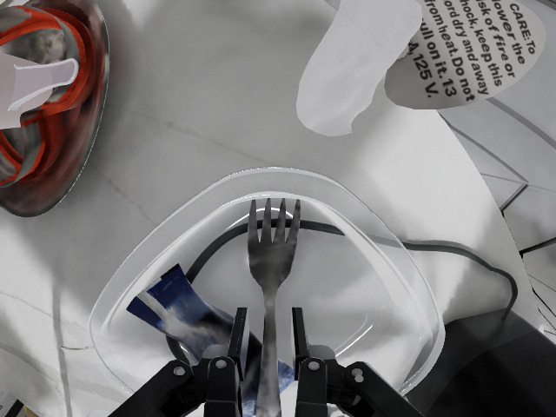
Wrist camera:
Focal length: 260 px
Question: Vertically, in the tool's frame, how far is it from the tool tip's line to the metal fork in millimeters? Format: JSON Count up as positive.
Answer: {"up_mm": 29}

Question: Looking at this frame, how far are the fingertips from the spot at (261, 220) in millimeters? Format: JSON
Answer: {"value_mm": 60}

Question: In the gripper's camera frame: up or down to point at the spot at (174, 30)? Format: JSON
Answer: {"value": "up"}

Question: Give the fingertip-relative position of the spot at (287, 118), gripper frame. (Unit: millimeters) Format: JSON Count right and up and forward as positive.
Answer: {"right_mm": 9, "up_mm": 109, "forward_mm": 23}

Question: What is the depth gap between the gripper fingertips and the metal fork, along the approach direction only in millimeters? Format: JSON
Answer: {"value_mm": 9}

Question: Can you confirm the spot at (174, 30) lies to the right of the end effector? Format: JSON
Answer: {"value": false}

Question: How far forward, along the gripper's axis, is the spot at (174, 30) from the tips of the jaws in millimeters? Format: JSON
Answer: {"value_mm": 25}

